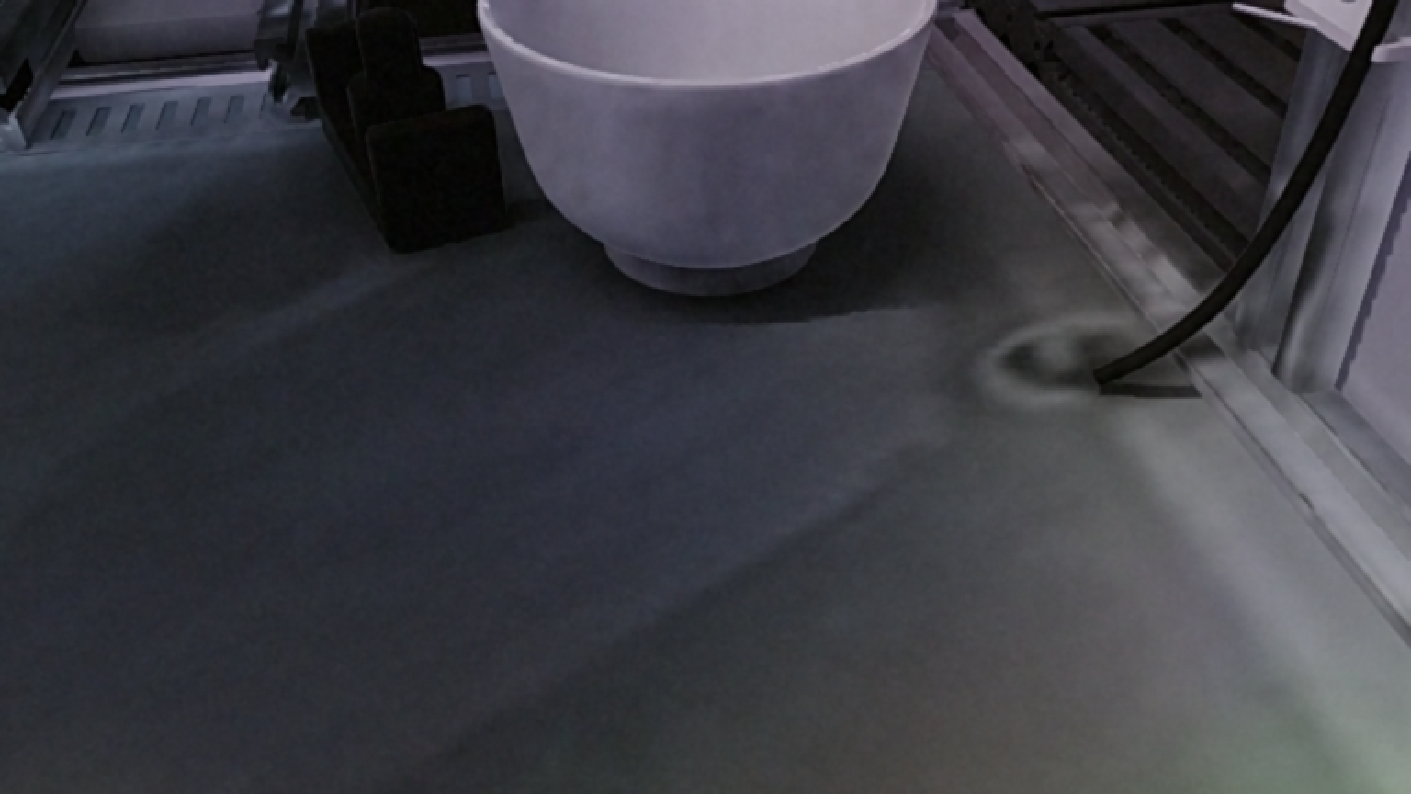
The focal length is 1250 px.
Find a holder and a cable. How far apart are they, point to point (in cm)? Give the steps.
Holder: pixel (366, 116), depth ≈ 36.5 cm
Cable: pixel (1163, 342), depth ≈ 28.6 cm
Gap across the image ≈ 21.5 cm
Depth gap = 36.5 - 28.6 = 7.9 cm
Total distance = √(gap across the image² + depth gap²) = √(21.5² + 7.9²) = 22.9 cm
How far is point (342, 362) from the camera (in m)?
0.315
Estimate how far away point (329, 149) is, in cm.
40.7
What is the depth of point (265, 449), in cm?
28.8
